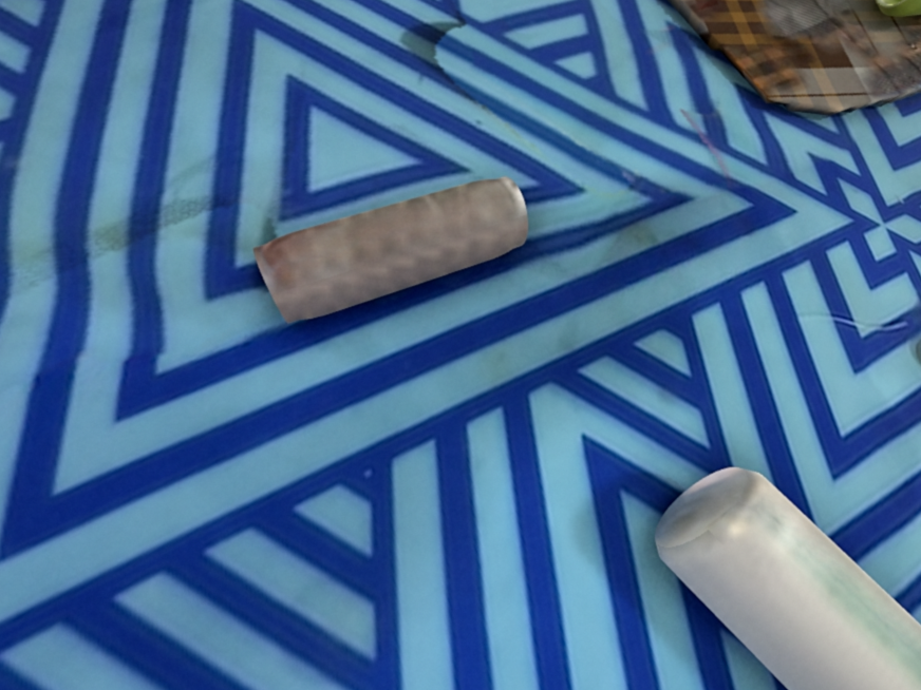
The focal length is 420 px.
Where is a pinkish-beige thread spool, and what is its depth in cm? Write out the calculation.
Pixel: (368, 260)
Opposite edges: (267, 287), (524, 201)
Size in pixels = sqrt((524 - 267)^2 + (287 - 201)^2) = 271 px
Actual size: about 6.0 cm
Distance = focal length * actual size / size in pixels = 420 * 6.0 / 271 = 9.3 cm
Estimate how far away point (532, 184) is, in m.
0.125
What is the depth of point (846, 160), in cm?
14.7
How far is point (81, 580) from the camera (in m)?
0.080
